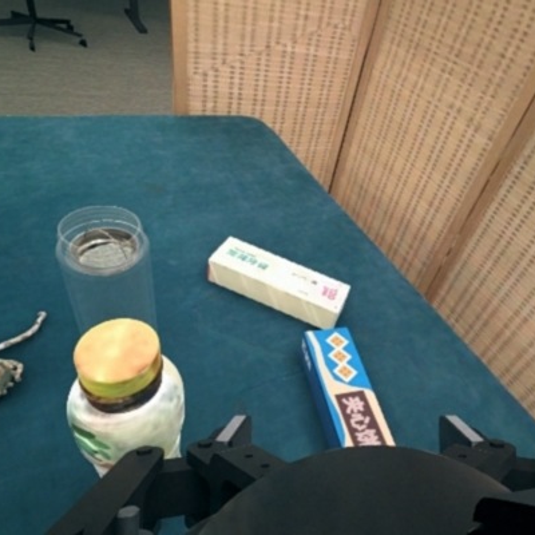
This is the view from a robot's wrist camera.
The left/right gap between the gripper fingers and the white toothpaste box at pixel <317, 309> measures 2.1 cm left.
I need to move sideways to line up with the clear jar, and the move is 17.6 cm left.
The lateral move that lines the hand up with the point at <62, 388> is 27.7 cm left.
In the tool frame, the up-or-down offset from the tool line to the white toothpaste box at pixel <317, 309> is 5.3 cm up.
The gap between the jaw tips and the point at <462, 357> is about 40.9 cm.
The white toothpaste box at pixel <317, 309> lies ahead of the gripper tips, along the gripper axis, by 32.4 cm.
The point at <524, 440> lies roughly 39.1 cm from the fingertips.
The tool-frame vertical offset from the gripper line to the clear jar comes out to 8.4 cm up.
